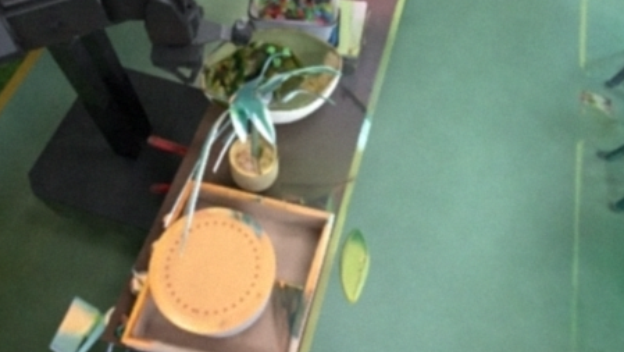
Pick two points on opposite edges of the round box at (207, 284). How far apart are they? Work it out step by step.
Physical size ≈ 16.0 cm
Opposite edges: (196, 332), (227, 208)
Size in pixels = √((227 - 196)² + (332 - 208)²) = 128 px
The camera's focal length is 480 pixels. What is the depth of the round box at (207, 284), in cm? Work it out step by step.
Distance = focal length × physical size / size in pixels = 480 × 16.0 / 128 = 60.0 cm
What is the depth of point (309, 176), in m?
0.823
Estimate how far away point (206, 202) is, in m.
0.758
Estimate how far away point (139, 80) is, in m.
1.909
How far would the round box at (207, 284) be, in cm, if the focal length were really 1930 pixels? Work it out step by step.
Distance = focal length × physical size / size in pixels = 1930 × 16.0 / 128 = 241.2 cm
